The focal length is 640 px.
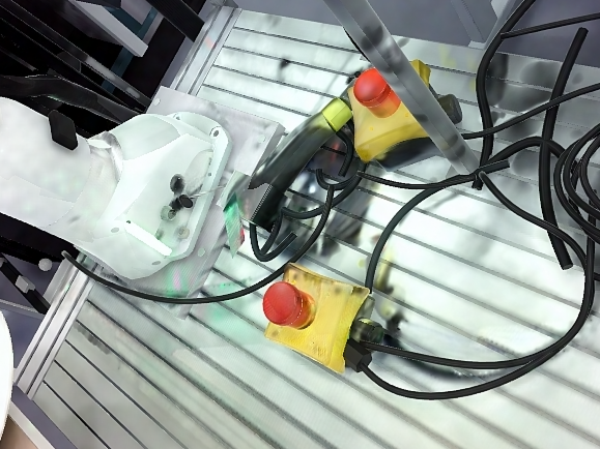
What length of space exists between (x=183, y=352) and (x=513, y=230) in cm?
38.3

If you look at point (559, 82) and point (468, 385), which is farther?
point (559, 82)

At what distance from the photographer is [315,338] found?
0.569 meters

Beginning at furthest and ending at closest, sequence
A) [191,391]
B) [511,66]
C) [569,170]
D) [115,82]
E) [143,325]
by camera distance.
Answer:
[115,82]
[143,325]
[191,391]
[511,66]
[569,170]

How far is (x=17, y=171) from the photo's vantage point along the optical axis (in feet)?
1.990

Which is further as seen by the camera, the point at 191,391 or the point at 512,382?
the point at 191,391

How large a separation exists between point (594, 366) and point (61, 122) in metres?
0.538

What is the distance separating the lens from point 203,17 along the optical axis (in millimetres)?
2200

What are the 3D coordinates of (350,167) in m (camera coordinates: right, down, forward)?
(0.054, -0.062, 0.684)

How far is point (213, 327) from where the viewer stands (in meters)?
0.710

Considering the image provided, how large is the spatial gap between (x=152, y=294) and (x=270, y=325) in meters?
0.218

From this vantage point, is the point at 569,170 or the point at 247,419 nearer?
the point at 569,170

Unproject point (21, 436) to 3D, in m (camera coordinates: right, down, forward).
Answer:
(-0.261, 0.198, 0.594)

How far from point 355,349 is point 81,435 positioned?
39.6 cm

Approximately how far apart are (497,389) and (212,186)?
0.396 m

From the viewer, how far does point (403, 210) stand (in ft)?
2.010

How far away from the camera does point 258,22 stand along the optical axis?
848mm

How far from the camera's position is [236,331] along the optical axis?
691 millimetres

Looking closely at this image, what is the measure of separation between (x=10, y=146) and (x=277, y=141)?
0.289 m

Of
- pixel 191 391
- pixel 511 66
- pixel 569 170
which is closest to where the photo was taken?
pixel 569 170

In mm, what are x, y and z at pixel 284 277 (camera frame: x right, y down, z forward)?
(-15, 50, 602)

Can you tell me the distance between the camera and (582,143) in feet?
1.717

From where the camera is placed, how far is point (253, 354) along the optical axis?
668 mm
